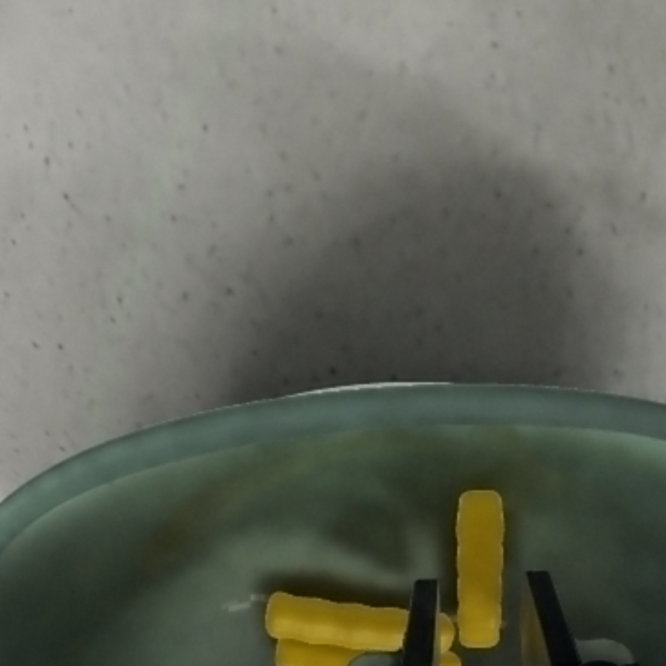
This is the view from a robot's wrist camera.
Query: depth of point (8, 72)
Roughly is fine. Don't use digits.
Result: Thirteen centimetres
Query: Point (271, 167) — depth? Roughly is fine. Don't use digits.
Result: Thirteen centimetres
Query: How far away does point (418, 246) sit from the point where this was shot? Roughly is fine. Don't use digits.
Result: Fourteen centimetres
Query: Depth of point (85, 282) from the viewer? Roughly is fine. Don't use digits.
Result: Fourteen centimetres
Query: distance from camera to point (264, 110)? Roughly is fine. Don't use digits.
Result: Thirteen centimetres
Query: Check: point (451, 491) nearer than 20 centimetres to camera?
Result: Yes
